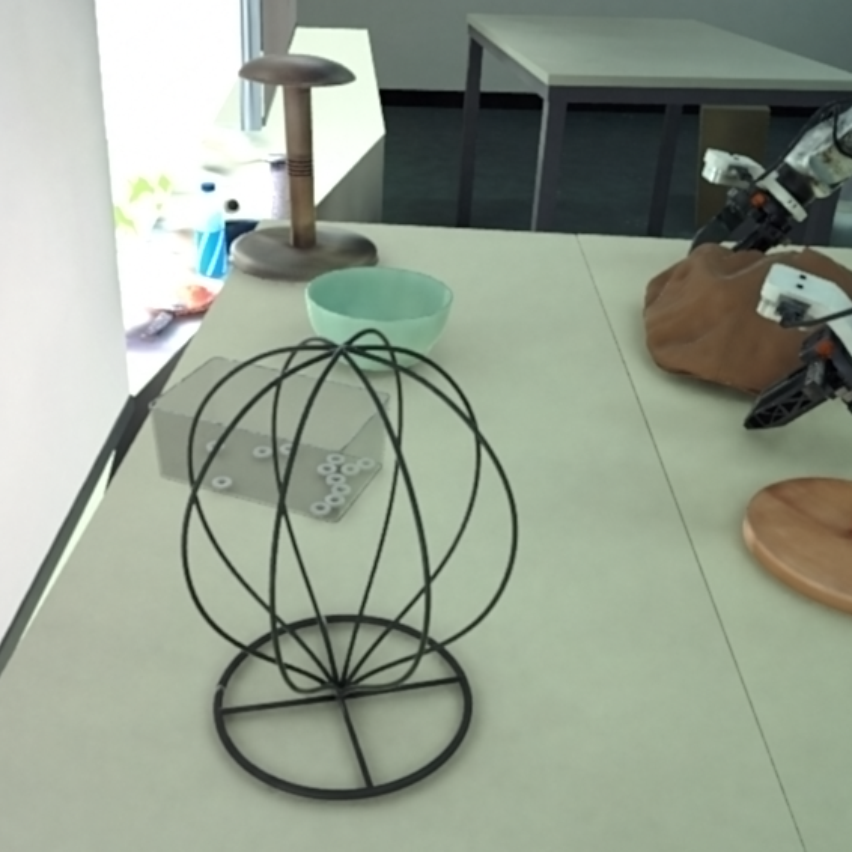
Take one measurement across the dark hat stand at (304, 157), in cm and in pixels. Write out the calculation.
Real size ≈ 23.7 cm
Endpoints: (304, 54), (304, 284)
Size in pixels = 284 - 54 = 230 px
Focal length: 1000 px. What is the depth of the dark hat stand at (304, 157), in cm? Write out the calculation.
Distance = focal length * real size / size in pixels = 1000 * 23.7 / 230 = 103.0 cm
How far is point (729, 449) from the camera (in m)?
0.776
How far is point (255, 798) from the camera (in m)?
0.466
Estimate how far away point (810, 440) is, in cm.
79.3
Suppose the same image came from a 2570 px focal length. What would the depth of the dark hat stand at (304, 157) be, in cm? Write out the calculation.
Distance = focal length * real size / size in pixels = 2570 * 23.7 / 230 = 264.8 cm
